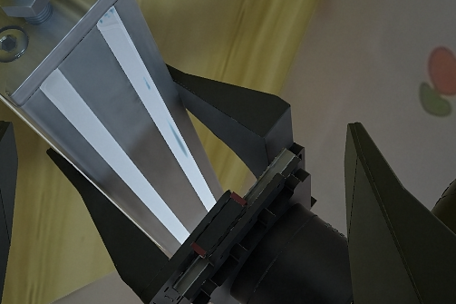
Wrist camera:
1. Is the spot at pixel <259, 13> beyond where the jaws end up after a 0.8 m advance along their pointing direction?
nope
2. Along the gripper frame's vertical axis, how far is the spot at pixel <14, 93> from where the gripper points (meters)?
down: 0.013 m
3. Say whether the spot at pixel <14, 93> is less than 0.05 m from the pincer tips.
nope
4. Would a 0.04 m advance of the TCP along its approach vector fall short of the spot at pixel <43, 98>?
yep
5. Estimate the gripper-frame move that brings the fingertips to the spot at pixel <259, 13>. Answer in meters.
right: 0.036 m, then down: 0.091 m, then forward: 0.342 m
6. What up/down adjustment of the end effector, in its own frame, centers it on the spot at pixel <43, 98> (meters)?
down: 0.022 m
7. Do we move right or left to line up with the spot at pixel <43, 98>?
left
